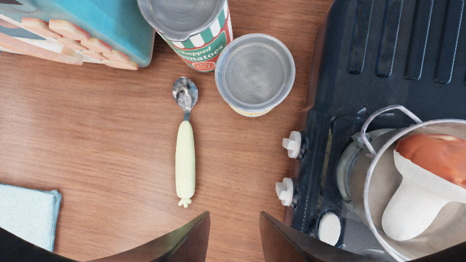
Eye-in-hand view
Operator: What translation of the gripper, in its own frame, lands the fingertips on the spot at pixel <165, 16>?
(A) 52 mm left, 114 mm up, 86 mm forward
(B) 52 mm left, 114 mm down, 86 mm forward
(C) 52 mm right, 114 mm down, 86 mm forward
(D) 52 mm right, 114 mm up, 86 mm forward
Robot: (A) 52 mm left, 114 mm up, 86 mm forward
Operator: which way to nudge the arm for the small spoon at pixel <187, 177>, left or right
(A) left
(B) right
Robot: (A) left
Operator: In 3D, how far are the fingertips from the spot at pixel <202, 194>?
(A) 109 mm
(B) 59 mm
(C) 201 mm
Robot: (A) 109 mm
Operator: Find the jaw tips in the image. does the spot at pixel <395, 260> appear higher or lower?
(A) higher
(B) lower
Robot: (B) lower
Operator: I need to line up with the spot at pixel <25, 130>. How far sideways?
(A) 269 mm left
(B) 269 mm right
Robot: (A) 269 mm left
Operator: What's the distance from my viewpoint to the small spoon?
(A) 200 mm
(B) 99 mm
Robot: (A) 200 mm
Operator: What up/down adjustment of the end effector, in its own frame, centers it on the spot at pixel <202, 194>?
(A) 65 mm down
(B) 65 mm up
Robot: (A) 65 mm down
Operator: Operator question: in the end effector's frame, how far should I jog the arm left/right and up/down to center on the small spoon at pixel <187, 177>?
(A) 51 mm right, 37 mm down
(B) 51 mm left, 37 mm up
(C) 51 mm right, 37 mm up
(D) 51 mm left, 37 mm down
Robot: (D) 51 mm left, 37 mm down
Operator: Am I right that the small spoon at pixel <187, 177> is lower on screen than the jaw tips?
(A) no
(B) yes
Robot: (A) no
